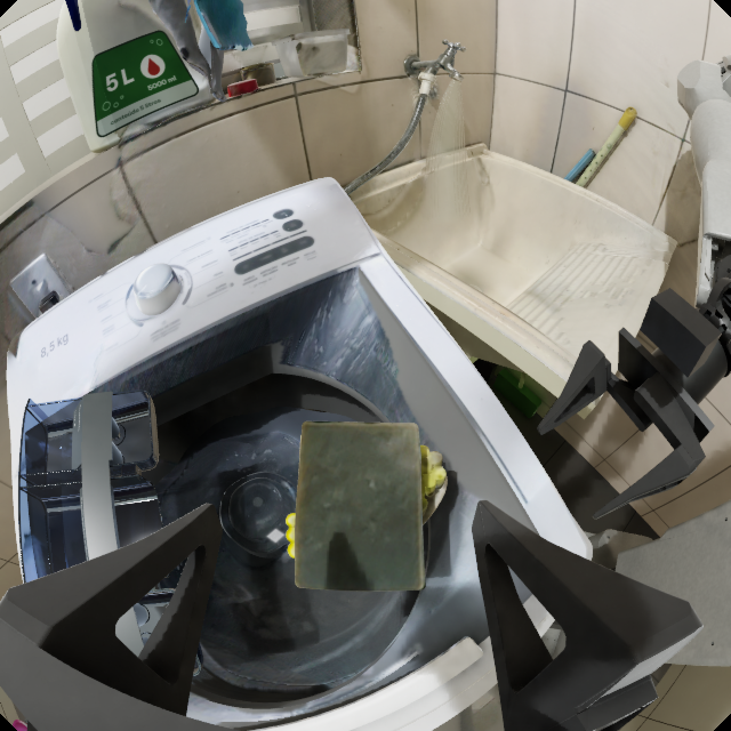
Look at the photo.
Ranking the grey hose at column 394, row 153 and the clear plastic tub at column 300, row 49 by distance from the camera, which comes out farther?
the grey hose
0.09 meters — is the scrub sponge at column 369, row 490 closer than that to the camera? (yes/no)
no
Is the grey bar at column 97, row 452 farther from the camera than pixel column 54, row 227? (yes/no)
no
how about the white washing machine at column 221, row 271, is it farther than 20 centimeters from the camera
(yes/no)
yes
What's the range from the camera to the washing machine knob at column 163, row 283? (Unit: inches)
13.1 inches
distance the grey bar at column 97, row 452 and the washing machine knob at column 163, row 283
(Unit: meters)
0.197 meters
